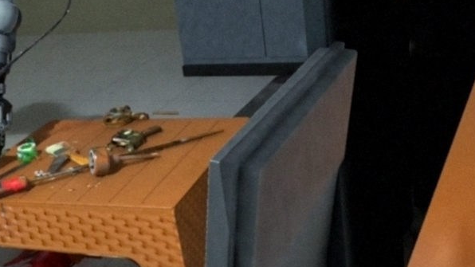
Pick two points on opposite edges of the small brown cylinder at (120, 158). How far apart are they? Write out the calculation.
Actual span ~ 13.3 cm
Edges: (88, 161), (158, 155)
Span in the image = sqrt((158 - 88)**2 + (161 - 155)**2) = 70 px
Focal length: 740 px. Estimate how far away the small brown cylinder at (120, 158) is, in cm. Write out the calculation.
Depth = focal length * actual span / span in the image = 740 * 13.3 / 70 = 140.6 cm
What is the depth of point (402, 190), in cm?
165.8
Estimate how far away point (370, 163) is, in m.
1.289
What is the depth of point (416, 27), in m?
1.689
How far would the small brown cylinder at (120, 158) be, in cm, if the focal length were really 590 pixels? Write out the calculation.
Depth = focal length * actual span / span in the image = 590 * 13.3 / 70 = 112.1 cm
